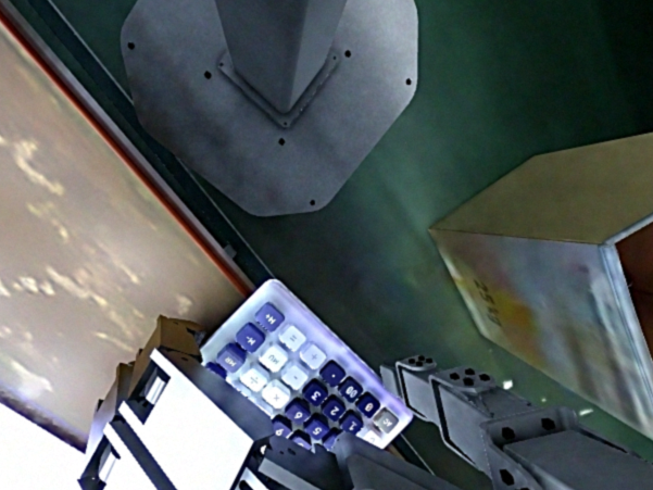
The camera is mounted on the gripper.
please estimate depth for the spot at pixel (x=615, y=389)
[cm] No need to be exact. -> 73 centimeters
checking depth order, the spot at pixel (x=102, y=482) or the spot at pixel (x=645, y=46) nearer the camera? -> the spot at pixel (x=102, y=482)
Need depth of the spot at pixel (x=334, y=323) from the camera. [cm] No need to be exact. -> 112 centimeters
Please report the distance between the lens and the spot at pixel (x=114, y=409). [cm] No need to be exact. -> 9 centimeters
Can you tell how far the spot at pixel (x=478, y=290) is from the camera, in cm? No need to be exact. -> 107 centimeters
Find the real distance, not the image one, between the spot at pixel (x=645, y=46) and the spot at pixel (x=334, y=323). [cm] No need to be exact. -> 160 centimeters
